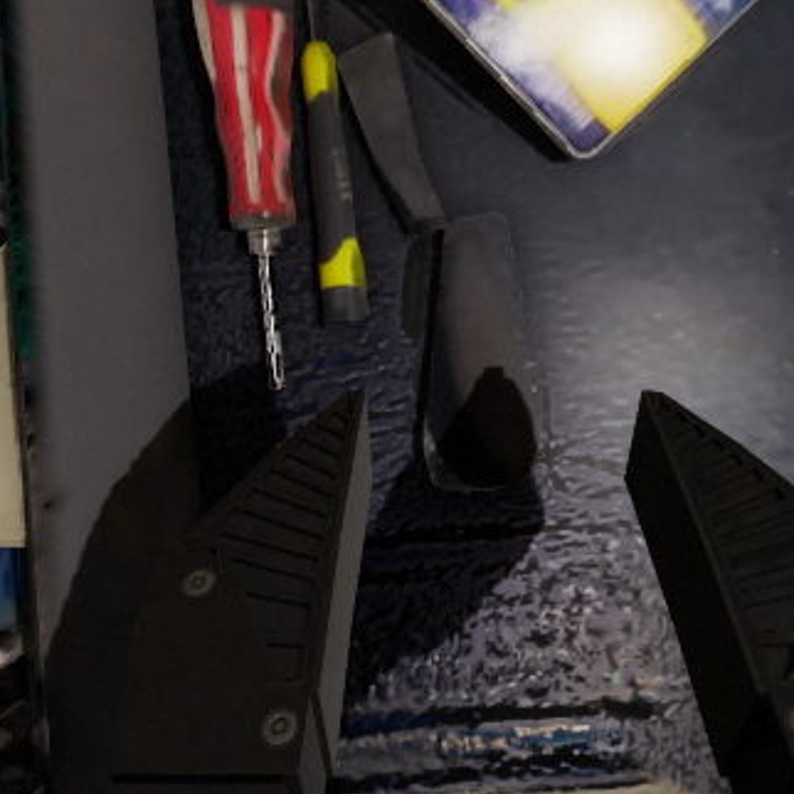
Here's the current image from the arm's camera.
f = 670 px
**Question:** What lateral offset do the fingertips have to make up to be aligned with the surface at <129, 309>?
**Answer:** I'd say 100 millimeters to the left.

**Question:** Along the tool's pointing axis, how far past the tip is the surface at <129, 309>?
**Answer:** 38 millimeters.

